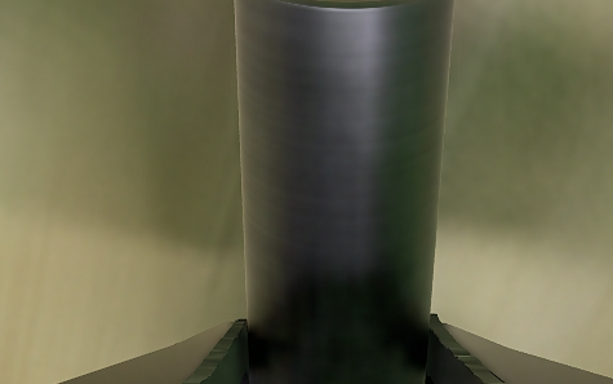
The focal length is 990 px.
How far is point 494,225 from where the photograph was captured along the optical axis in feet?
0.844

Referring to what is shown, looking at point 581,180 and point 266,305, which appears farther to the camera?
point 581,180

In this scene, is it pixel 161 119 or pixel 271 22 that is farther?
pixel 161 119

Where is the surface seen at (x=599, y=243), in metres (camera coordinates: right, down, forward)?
(0.079, 0.014, 0.264)

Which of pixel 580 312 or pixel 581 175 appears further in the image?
pixel 580 312

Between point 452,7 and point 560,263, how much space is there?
0.472 ft

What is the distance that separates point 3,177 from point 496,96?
0.388ft

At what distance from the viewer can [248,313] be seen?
0.168m

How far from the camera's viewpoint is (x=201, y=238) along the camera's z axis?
0.250m

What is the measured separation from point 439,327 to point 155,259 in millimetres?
103

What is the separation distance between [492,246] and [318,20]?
14.5 cm

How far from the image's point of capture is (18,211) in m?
0.240

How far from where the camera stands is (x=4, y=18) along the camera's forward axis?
212 millimetres

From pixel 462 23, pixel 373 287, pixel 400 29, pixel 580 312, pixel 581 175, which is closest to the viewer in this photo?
pixel 400 29

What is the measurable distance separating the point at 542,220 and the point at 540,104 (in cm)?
3.6

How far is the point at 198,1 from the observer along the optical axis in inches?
8.42

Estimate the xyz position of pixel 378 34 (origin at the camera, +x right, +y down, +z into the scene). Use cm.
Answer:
(1.0, -2.1, 13.1)

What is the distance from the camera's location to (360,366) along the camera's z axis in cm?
15.9

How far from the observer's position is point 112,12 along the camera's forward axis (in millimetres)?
213

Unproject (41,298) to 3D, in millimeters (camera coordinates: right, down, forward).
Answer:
(-68, 27, 256)

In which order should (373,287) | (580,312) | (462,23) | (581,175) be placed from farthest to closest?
(580,312)
(581,175)
(462,23)
(373,287)

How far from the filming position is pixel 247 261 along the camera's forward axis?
0.531ft

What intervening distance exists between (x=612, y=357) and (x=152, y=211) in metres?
0.143
